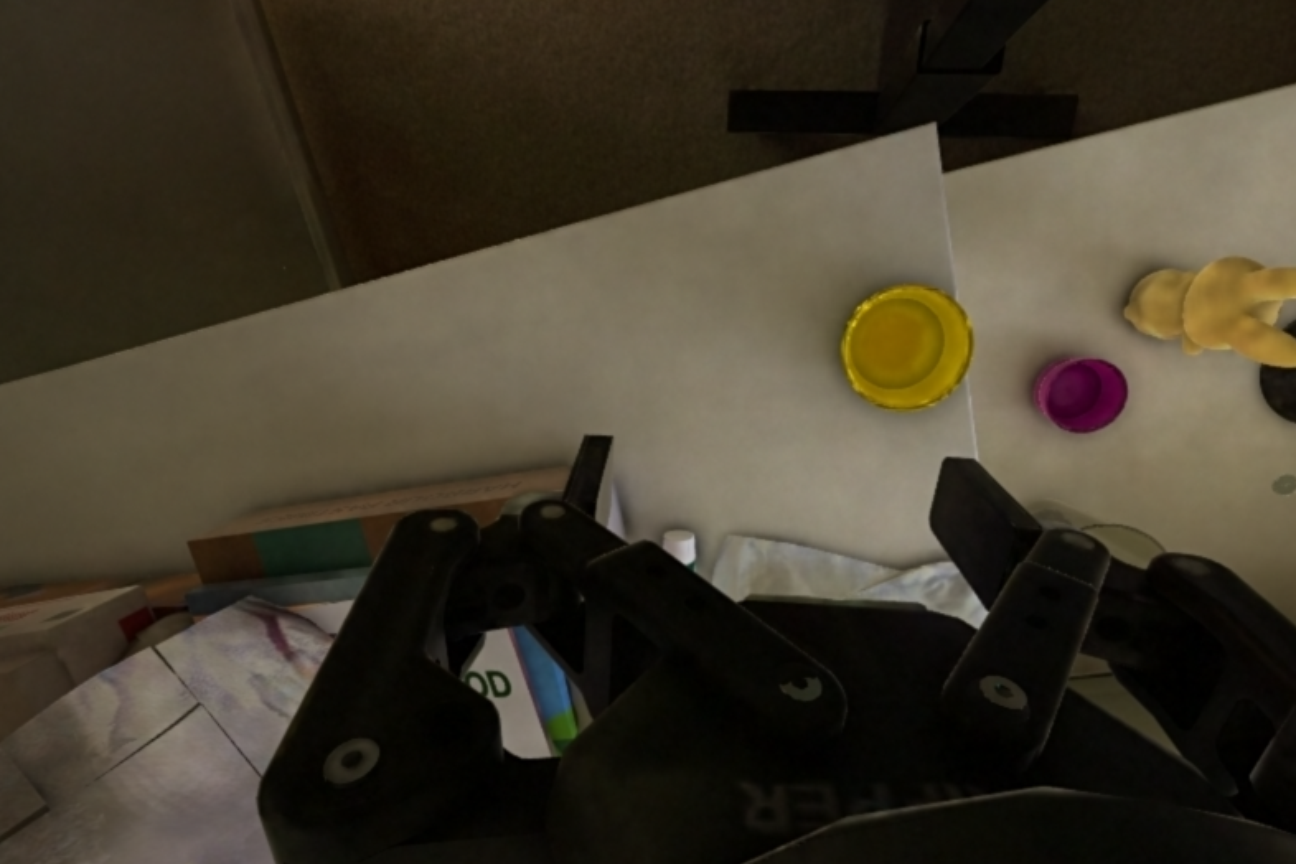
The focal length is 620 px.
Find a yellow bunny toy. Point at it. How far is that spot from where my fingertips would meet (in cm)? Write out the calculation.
Where the fingertips would meet: at (769, 459), depth ≈ 17.5 cm
Yellow bunny toy: at (1235, 307), depth ≈ 39.6 cm
Ahead = object depth - fingertip depth = 39.6 - 17.5 = 22.1 cm
Right of the fingertips ≈ 33.0 cm
Down from the fingertips ≈ -9.4 cm
Straight-line distance = √(ahead² + right² + down²) = √(22.1² + 33.0² + (-9.4)²) = 40.8 cm
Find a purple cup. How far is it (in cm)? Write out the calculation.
Position in the image: (1067, 396)
Edge pixels: (1080, 359), (1080, 433)
Apparent size = 433 - 359 = 74 px
Actual size ≈ 6.2 cm
Distance = focal length · actual size / apparent size = 620 · 6.2 / 74 = 51.9 cm
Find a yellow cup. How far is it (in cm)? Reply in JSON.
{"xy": [881, 358], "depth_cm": 32.0}
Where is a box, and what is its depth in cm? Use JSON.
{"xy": [99, 630], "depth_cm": 34.8}
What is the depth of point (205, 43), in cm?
120.9
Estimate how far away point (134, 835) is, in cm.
25.5
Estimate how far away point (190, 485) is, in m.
0.409
